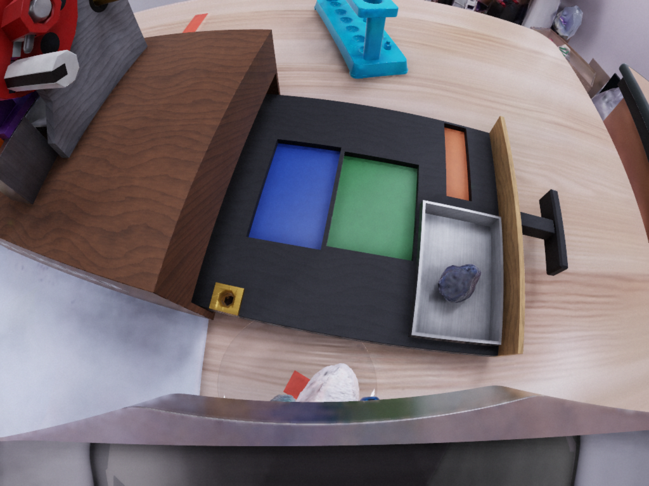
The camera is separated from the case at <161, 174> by 13.3 cm.
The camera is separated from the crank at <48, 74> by 7.2 cm.
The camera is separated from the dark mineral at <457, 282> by 16.5 cm.
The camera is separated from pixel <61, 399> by 15.7 cm.
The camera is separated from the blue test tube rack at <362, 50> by 26.8 cm.
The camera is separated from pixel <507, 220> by 18.0 cm.
